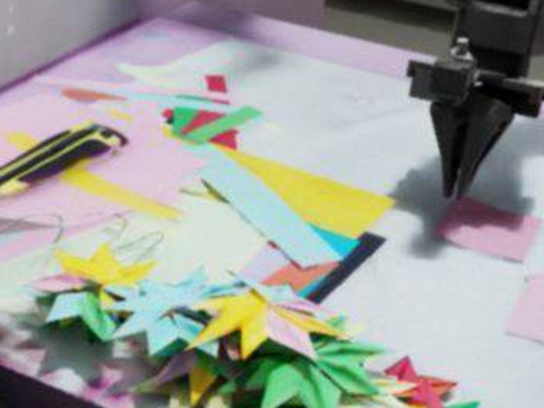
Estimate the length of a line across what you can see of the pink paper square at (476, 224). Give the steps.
Physical span ≈ 7.1 cm
Edges: (444, 215), (532, 241)
Apparent span = √((532 − 444)² + (241 − 215)²) = 92 px
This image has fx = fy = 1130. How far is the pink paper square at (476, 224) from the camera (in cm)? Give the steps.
Distance from the camera = focal length × physical span ÷ apparent span = 1130 × 7.1 ÷ 92 = 87.2 cm
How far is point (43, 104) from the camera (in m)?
1.041
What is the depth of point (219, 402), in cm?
68.1
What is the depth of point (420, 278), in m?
0.832
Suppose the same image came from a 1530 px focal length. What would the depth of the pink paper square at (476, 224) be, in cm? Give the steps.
Distance from the camera = focal length × physical span ÷ apparent span = 1530 × 7.1 ÷ 92 = 118.1 cm
